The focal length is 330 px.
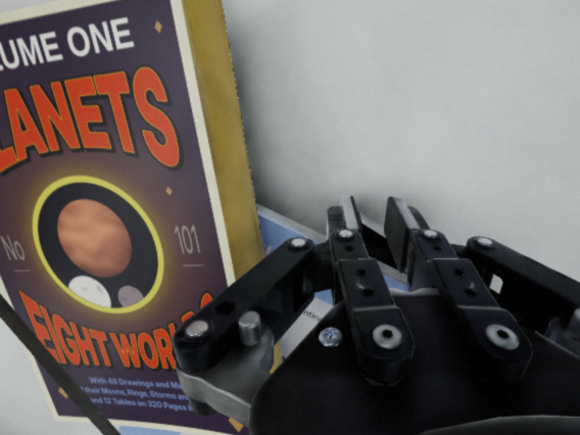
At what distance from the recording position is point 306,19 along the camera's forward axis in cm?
14.6

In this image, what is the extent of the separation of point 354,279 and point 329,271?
2.9 cm

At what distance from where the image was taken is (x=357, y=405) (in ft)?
0.215

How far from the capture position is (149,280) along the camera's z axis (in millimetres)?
152

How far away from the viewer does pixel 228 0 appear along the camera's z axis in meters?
0.147

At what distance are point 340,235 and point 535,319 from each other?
0.226 feet

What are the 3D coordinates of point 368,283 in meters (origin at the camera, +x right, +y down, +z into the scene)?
(0.022, 0.018, 0.090)

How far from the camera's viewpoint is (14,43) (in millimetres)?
135

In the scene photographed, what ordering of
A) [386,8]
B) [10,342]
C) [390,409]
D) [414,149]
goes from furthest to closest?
[10,342] → [414,149] → [386,8] → [390,409]

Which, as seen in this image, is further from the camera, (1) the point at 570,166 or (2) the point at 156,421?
(2) the point at 156,421

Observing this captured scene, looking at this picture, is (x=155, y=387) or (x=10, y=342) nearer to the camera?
(x=155, y=387)

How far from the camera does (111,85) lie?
0.425ft

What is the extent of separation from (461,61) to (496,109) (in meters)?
0.030

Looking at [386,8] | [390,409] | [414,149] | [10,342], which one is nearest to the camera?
[390,409]

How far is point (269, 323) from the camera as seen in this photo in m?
0.102

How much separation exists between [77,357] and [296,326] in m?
0.113

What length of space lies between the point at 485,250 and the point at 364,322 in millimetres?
66

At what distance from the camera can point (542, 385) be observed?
2.59 inches

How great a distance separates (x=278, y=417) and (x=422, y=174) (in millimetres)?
138

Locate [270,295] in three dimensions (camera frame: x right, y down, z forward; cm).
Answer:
(-0.5, 2.3, 9.9)

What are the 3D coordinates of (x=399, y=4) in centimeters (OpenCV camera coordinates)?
(4.9, -9.4, 13.9)

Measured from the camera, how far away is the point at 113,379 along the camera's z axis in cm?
17.8
